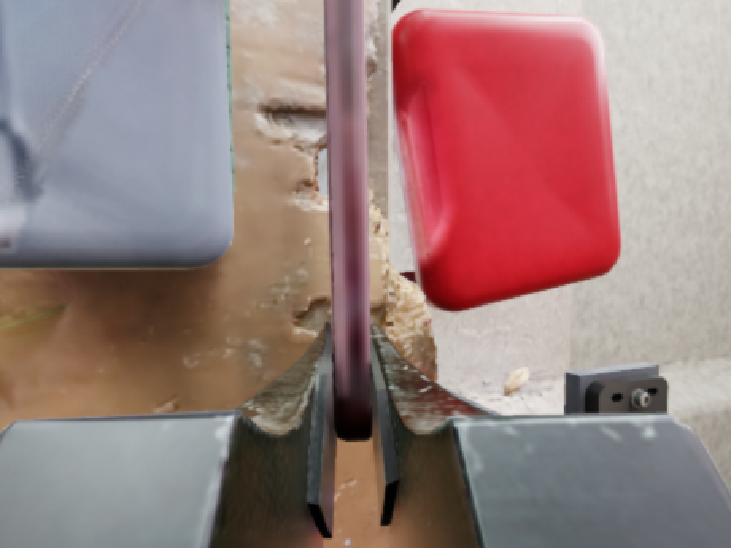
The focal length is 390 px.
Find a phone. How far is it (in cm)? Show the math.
Location: (348, 324)
Edges: (327, 181), (368, 180)
Size in the image = √((368 - 327)² + (181 - 180)²) = 41 px
Real size ≈ 1.1 cm
Depth = focal length · real size / size in the image = 390 · 1.1 / 41 = 10.5 cm
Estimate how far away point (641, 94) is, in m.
1.271
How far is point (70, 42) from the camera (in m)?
0.073
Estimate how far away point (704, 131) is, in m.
1.388
